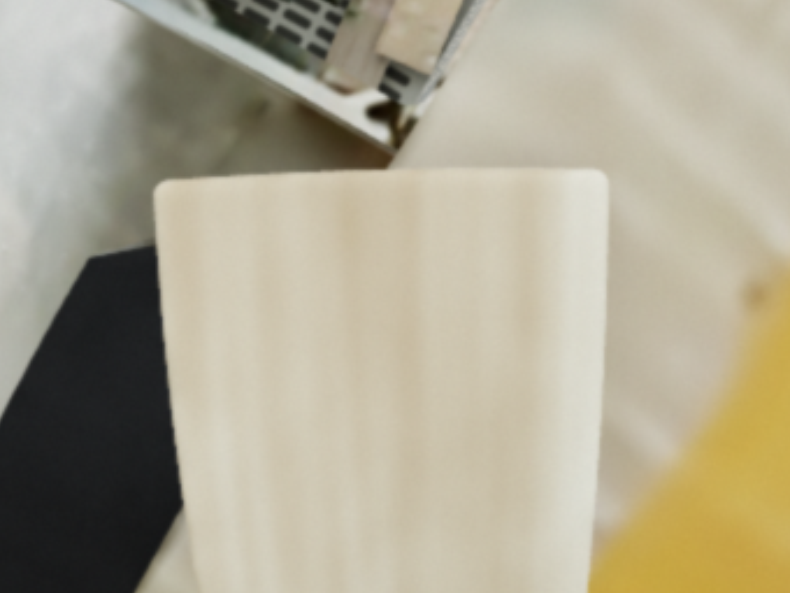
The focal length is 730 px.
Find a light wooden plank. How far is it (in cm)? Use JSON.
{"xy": [442, 298], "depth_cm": 7.5}
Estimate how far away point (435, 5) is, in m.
0.54
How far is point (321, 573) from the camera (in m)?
0.08
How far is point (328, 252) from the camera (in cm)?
7.4
